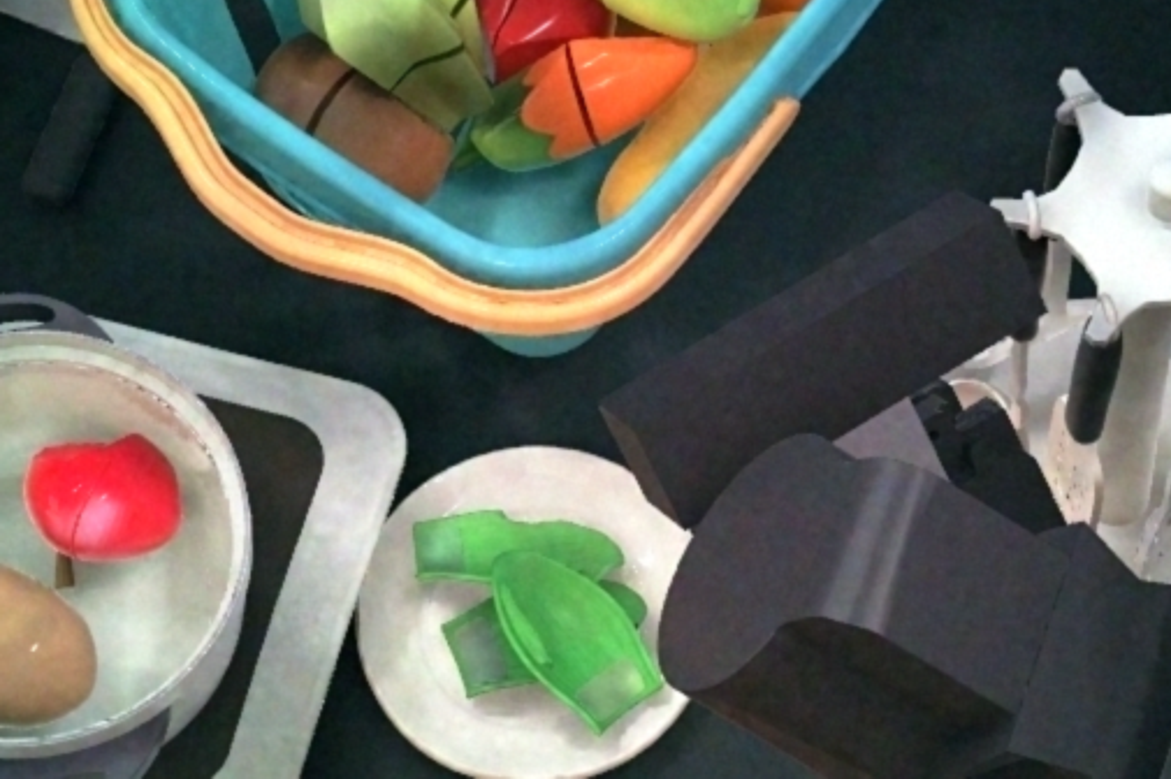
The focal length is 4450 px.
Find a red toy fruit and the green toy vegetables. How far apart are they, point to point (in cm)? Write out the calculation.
Red toy fruit: at (126, 476), depth ≈ 116.9 cm
Green toy vegetables: at (583, 659), depth ≈ 121.9 cm
Gap in the image plane ≈ 12.9 cm
Depth gap = 121.9 - 116.9 = 5.0 cm
Distance = √(gap in the image plane² + depth gap²) = √(12.9² + 5.0²) = 13.8 cm
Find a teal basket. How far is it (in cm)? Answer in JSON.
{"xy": [566, 284], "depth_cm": 115.1}
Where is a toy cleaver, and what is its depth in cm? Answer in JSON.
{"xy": [54, 147], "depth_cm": 129.0}
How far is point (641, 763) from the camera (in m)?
1.224
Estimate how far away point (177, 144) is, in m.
1.155
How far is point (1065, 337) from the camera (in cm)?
126.7
